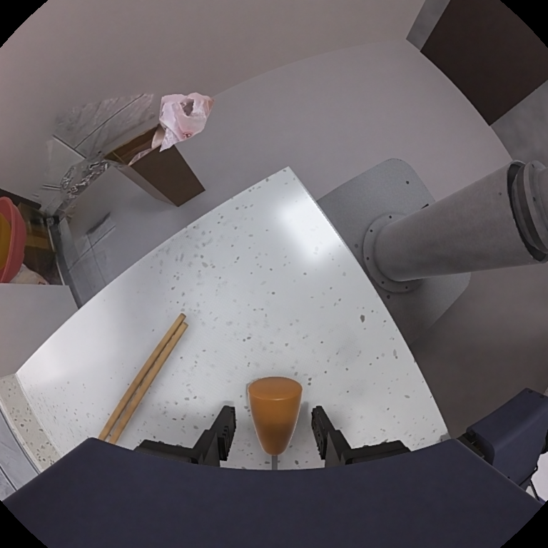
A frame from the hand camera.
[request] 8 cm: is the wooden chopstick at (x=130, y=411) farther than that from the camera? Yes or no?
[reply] yes
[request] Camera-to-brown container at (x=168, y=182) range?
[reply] about 81.2 cm
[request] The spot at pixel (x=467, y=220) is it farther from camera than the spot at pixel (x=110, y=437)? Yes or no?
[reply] yes
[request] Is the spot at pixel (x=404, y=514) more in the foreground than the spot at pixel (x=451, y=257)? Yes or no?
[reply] yes
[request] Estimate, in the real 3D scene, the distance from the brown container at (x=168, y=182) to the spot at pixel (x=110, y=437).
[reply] about 85.9 cm
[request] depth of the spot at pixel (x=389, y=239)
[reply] about 59.3 cm
